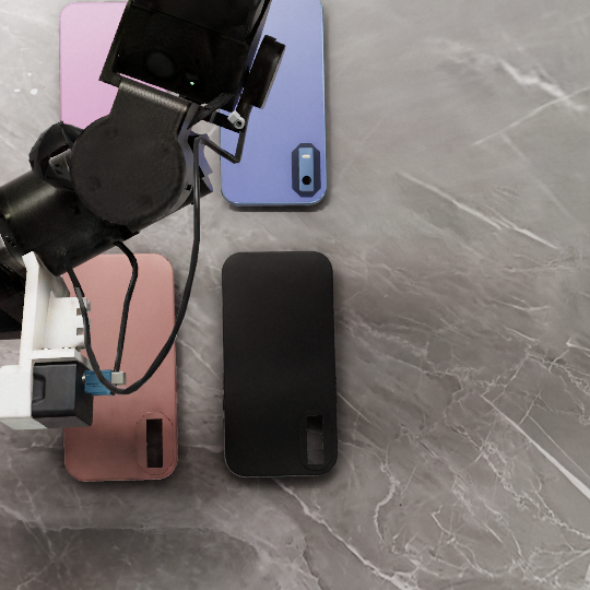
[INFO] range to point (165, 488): 1132 mm
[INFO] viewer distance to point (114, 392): 871 mm
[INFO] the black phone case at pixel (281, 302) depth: 1143 mm
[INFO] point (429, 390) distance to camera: 1153 mm
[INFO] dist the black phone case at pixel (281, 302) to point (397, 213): 102 mm
